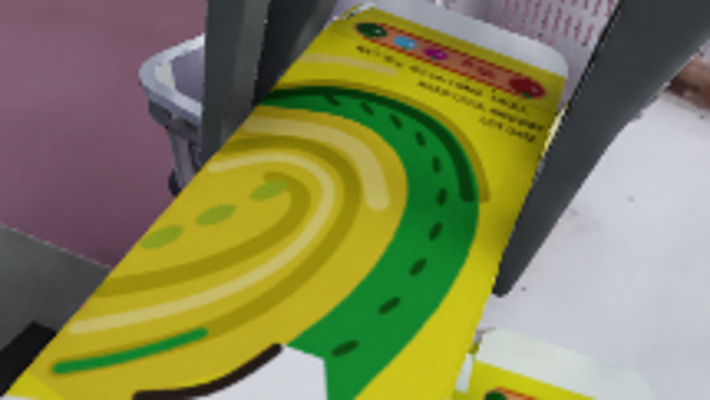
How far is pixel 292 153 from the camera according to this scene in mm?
121

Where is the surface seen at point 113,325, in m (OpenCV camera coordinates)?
(-0.035, 0.018, 0.096)

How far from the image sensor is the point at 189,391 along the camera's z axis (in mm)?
90

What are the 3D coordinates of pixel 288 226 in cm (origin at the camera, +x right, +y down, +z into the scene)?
(-1.1, 0.5, 11.0)

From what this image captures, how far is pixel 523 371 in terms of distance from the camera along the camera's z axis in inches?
7.33

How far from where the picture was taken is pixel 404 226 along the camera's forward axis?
0.112m

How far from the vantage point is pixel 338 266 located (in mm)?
106

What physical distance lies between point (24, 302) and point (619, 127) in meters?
0.939

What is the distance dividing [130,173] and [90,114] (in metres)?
0.254

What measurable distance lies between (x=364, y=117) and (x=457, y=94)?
2.2 centimetres

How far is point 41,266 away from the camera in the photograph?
3.086 feet

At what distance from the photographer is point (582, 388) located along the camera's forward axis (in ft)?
0.602

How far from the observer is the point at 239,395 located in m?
0.090

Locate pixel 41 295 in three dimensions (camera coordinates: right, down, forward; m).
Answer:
(-0.420, 0.132, 0.901)

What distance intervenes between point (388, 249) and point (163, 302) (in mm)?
37

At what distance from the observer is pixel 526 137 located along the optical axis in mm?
130
